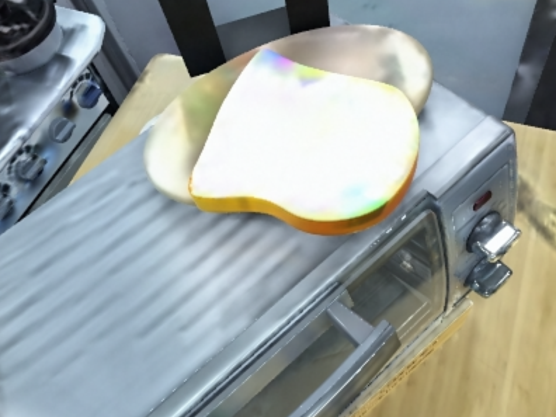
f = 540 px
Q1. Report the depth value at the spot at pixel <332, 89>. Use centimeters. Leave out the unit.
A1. 35.4

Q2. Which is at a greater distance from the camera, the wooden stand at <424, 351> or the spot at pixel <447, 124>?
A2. wooden stand at <424, 351>

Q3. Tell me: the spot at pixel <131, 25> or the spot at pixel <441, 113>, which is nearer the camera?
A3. spot at pixel <441, 113>

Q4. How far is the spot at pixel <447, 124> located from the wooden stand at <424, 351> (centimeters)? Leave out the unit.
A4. 23.3

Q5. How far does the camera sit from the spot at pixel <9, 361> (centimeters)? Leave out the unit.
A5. 34.3

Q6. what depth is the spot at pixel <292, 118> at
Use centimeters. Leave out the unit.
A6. 34.7

